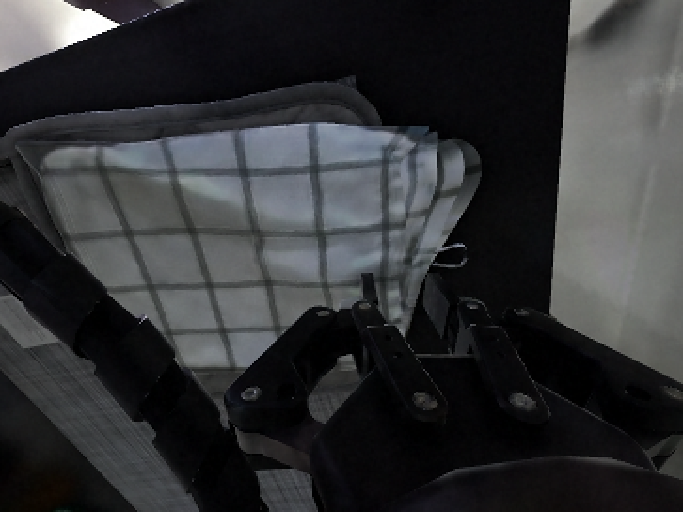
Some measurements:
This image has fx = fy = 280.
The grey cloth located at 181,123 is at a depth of 15.6 centimeters.
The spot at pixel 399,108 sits 16.2 centimeters from the camera.
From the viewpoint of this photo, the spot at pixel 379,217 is 16.6 centimeters away.
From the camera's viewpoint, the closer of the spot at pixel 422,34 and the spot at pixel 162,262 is the spot at pixel 422,34.
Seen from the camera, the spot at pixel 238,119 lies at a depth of 15.6 centimeters.
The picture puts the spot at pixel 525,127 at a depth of 16.5 centimeters.
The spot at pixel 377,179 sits 15.9 centimeters from the camera.
